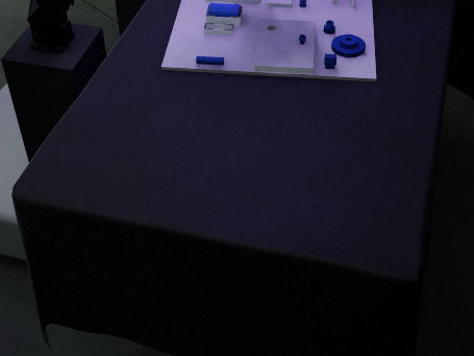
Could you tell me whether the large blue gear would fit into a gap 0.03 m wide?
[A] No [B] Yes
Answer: A
